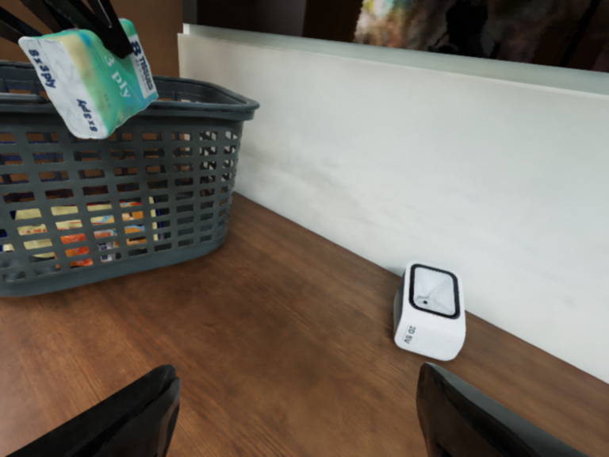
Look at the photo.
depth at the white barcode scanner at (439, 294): 469 mm
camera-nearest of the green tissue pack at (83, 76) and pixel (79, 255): the green tissue pack at (83, 76)
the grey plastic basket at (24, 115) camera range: 300 mm
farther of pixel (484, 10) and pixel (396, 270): pixel (396, 270)
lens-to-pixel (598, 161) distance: 369 mm
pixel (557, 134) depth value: 384 mm
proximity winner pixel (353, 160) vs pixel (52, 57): pixel (52, 57)
